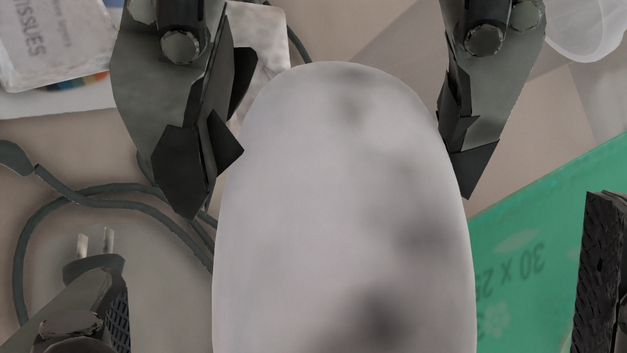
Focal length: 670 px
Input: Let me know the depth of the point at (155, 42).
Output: 14.7 cm.
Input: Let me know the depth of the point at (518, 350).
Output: 37.5 cm.
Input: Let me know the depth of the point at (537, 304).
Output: 37.2 cm.
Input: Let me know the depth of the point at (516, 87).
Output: 15.4 cm.
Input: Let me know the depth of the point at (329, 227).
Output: 13.9 cm.
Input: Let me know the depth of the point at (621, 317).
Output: 9.1 cm.
